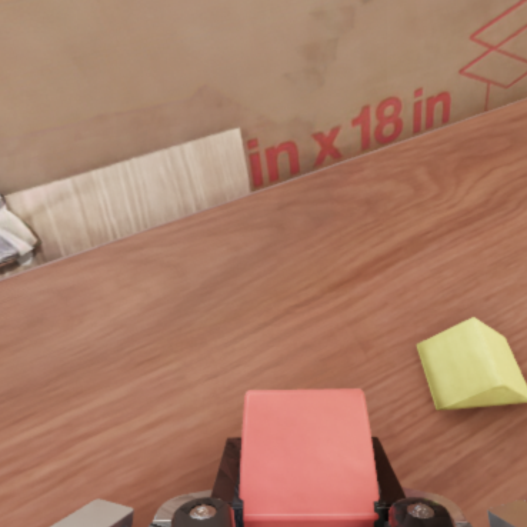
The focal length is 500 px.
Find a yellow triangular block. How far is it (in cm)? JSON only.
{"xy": [476, 380], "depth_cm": 19.0}
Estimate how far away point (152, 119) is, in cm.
26.3
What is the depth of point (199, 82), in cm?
26.5
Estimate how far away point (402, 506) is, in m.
0.10
